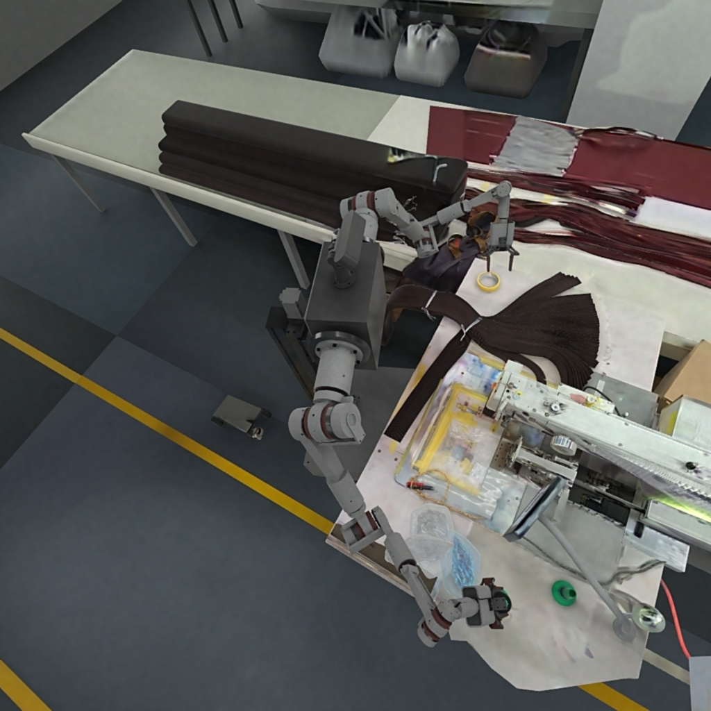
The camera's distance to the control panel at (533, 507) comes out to 114 centimetres.
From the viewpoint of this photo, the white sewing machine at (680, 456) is 118 centimetres away.
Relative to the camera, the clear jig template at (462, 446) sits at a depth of 153 centimetres.
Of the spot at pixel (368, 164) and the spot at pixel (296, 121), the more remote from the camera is the spot at pixel (296, 121).
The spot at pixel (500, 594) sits 114 centimetres from the camera.
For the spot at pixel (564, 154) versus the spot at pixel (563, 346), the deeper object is the spot at pixel (564, 154).
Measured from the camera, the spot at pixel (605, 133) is 229 centimetres away.
